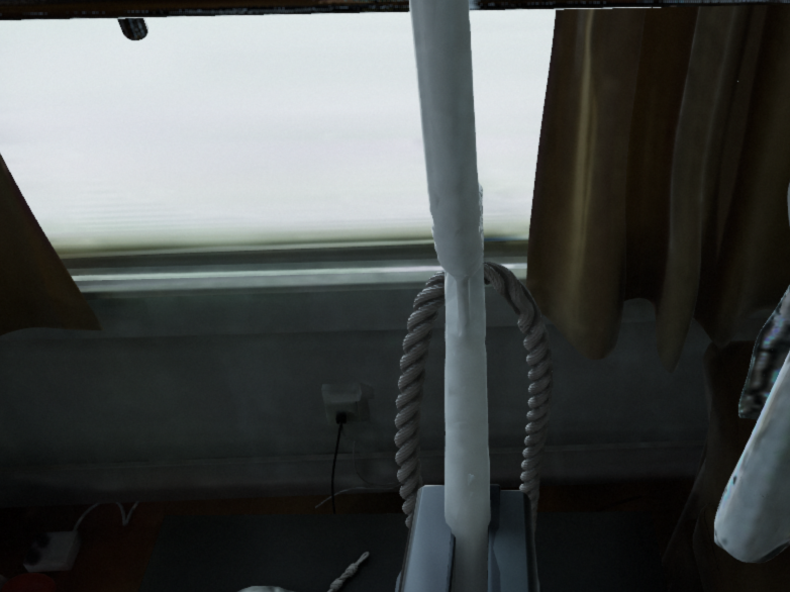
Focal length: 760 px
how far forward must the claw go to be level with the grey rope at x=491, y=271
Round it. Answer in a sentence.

Along the gripper's pointing direction, the grey rope at x=491, y=271 lies ahead of the fingertips by 8 inches.

